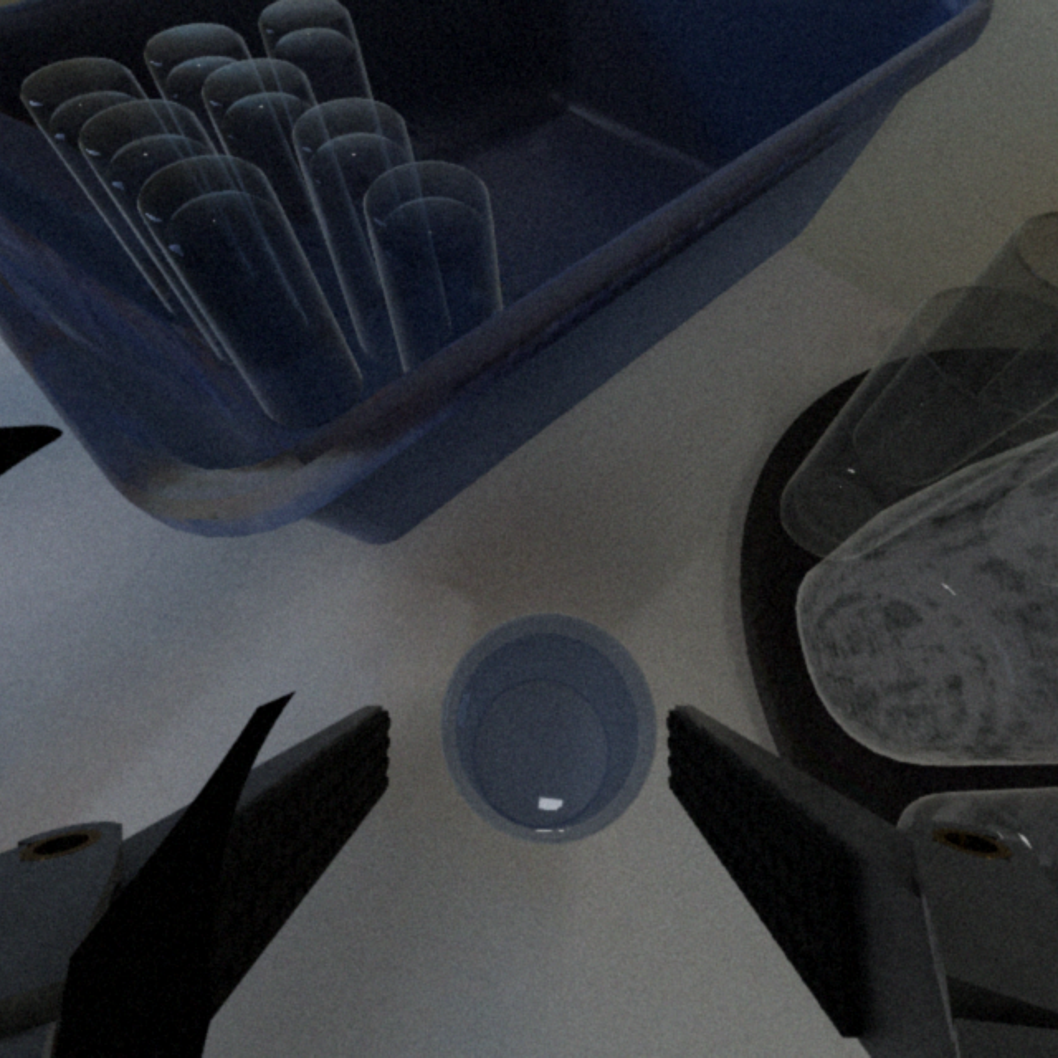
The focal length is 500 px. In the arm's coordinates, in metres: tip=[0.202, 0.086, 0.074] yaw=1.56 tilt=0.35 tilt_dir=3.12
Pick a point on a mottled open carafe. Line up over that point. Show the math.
Mottled open carafe: at (961, 630)
Spot straight below the gripper: (530, 758)
Error right in the picture ≈ 0.133 m
Error up in the picture ≈ 0.031 m
Picture right, in the arm's axes = (cos(yaw), sin(yaw)) = (cos(1.56), sin(1.56)) = (0.011, 1.000)
Picture up, in the arm's axes = (-sin(yaw), cos(yaw)) = (-1.000, 0.011)
Move = error right × picture right + error up × picture up = 0.133 × (0.011, 1.000) + 0.031 × (-1.000, 0.011) = (-0.030, 0.133) m
New position = tip + move = (0.202, 0.086) + (-0.030, 0.133) = (0.172, 0.219) m
Length of the move = √((-0.030)² + 0.133²) = 0.136 m
Lined up to begin with (within 0.02 m)? 0.136 ≥ 0.02, so no
